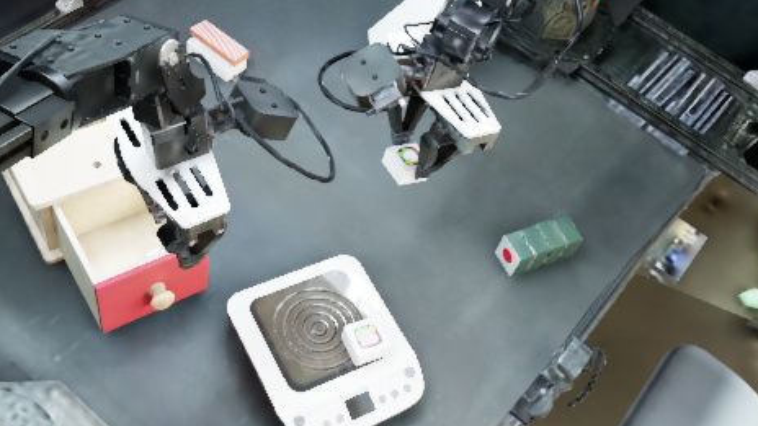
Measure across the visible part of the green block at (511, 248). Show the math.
Actual span ≈ 4.9 cm
Edges: (503, 236), (525, 270)
Span in the image = sqrt((525 - 503)^2 + (270 - 236)^2) = 40 px
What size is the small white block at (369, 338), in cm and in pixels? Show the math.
Actual span ≈ 4.1 cm
Edges: (346, 347), (385, 333)
Span in the image = sqrt((385 - 346)^2 + (347 - 333)^2) = 41 px
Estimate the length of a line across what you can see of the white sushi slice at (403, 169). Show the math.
Actual span ≈ 4.3 cm
Edges: (399, 145), (407, 184)
Span in the image = sqrt((407 - 399)^2 + (184 - 145)^2) = 40 px
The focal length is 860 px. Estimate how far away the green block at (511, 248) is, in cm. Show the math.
Depth = focal length * actual span / span in the image = 860 * 4.9 / 40 = 105.3 cm
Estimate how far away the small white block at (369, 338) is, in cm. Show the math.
Depth = focal length * actual span / span in the image = 860 * 4.1 / 41 = 86.0 cm
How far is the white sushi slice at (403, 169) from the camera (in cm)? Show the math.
Depth = focal length * actual span / span in the image = 860 * 4.3 / 40 = 92.5 cm
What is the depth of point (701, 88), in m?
1.255
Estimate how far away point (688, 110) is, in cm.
122.3
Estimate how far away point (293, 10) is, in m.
1.191
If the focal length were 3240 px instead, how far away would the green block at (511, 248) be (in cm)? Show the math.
Depth = focal length * actual span / span in the image = 3240 * 4.9 / 40 = 396.9 cm
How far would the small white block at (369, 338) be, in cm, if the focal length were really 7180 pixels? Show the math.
Depth = focal length * actual span / span in the image = 7180 * 4.1 / 41 = 718.0 cm
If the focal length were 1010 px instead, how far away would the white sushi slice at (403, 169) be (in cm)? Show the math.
Depth = focal length * actual span / span in the image = 1010 * 4.3 / 40 = 108.6 cm
